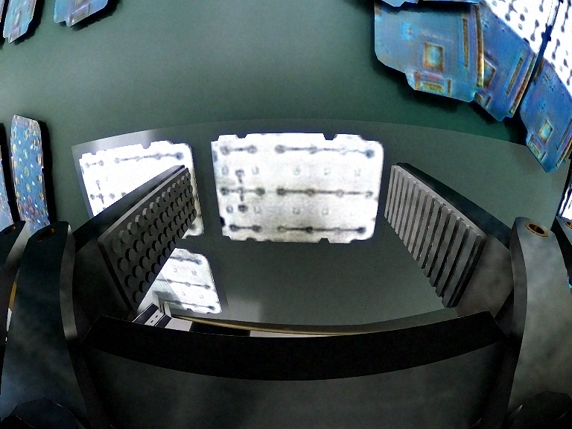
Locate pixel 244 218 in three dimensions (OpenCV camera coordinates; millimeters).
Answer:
(-18, 2, 109)

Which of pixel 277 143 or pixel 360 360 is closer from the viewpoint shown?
pixel 360 360

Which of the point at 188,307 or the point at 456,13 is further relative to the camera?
the point at 188,307

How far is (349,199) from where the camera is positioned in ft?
0.332

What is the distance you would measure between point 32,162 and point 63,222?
0.129 metres

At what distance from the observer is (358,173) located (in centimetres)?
9.6

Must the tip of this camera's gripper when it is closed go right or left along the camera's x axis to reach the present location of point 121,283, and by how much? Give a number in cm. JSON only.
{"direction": "left", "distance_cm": 4.0}

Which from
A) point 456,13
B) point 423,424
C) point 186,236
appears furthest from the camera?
point 186,236

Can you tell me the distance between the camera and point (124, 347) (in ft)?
0.067

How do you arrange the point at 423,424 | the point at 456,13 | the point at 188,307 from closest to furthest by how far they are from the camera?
1. the point at 423,424
2. the point at 456,13
3. the point at 188,307

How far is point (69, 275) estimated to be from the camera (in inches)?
1.07

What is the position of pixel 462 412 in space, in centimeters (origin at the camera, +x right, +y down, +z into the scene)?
(1.6, 1.8, 1.3)

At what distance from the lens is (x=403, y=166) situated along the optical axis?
0.275 ft

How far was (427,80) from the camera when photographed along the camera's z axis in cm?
7.5

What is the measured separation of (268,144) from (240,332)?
0.538m

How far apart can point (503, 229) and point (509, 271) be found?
12 mm

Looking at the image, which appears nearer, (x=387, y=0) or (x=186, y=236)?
(x=387, y=0)

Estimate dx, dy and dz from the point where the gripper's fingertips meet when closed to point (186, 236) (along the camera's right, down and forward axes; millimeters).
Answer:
(-51, 24, 12)

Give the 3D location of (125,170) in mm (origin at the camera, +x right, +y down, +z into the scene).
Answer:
(-76, -21, 100)

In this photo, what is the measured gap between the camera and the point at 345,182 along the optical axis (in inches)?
3.86

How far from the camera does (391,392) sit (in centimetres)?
1.7

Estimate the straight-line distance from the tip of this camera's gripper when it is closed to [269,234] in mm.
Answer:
26

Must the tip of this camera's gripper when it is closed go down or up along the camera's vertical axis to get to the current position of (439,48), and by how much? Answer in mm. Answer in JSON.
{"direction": "up", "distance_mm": 51}

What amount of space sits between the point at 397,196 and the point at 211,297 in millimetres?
109

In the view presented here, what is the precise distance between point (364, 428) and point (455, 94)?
0.108 meters

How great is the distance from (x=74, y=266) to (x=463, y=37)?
142mm

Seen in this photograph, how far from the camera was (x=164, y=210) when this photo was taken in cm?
7.1
